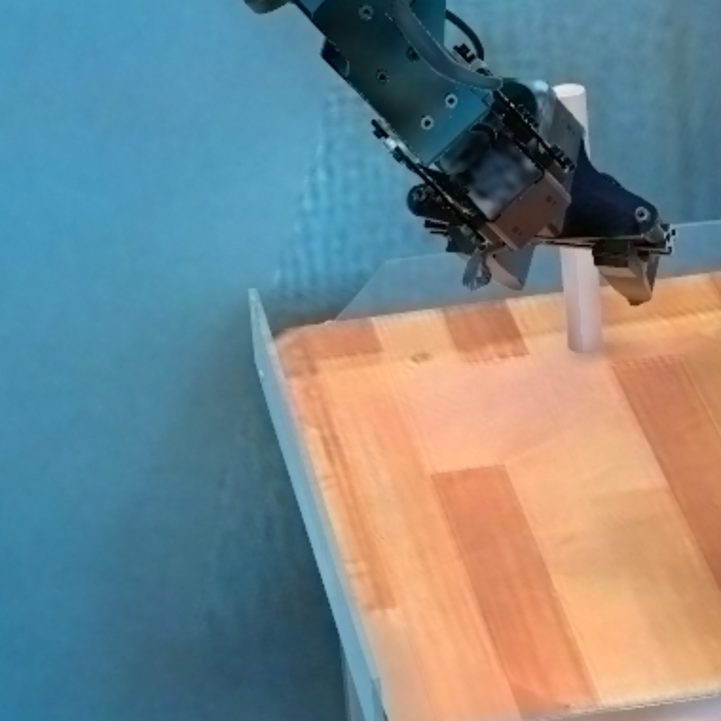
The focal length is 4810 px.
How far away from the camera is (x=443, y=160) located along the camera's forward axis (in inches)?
68.97

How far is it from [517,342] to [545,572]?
22.8cm

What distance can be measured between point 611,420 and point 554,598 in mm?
165

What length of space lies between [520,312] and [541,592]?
0.916ft

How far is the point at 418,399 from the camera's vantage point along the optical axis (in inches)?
79.40

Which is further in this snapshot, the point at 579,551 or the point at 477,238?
the point at 579,551

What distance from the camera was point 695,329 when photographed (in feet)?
6.761

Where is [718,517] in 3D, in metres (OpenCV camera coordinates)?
(0.140, 0.061, 1.887)

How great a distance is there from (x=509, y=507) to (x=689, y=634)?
139mm

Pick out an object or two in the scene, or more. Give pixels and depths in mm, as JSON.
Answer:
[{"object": "pale cylindrical rod", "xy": [585, 298], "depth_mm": 2036}]

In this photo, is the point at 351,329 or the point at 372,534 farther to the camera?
the point at 351,329

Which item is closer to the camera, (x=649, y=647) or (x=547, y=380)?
(x=649, y=647)

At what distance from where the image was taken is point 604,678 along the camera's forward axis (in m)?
1.768

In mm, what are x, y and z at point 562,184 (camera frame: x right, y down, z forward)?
(76, -66, 1809)

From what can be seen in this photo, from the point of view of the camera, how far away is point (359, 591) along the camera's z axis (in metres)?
1.853

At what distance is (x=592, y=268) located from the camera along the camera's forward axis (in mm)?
2033

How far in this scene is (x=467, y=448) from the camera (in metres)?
1.966

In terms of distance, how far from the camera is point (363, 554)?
1882 mm
